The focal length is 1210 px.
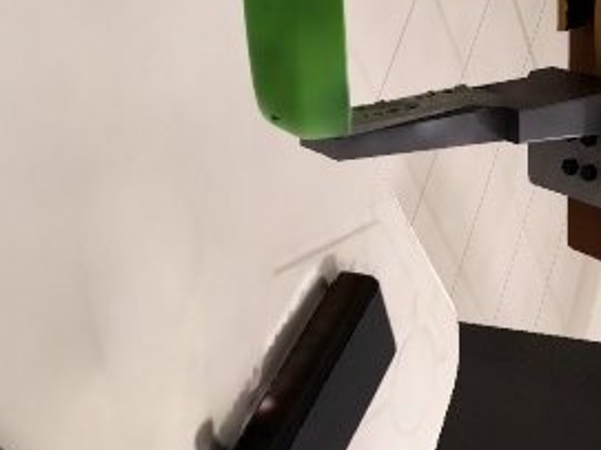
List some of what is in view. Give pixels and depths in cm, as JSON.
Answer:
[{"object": "black flat case", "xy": [316, 389], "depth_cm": 60.7}]

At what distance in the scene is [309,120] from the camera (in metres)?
0.223

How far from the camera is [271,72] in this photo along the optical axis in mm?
215

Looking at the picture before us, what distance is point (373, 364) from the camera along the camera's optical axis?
66.6 cm

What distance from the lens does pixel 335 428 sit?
0.630 metres

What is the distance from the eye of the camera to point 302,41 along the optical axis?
8.23 inches

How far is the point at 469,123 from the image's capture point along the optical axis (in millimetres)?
247

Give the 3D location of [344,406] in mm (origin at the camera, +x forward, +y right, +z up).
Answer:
(638, 24, -96)

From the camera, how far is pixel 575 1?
0.280 m

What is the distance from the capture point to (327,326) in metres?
0.636

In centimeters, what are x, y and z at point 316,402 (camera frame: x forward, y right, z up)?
(60.6, 0.8, -8.9)
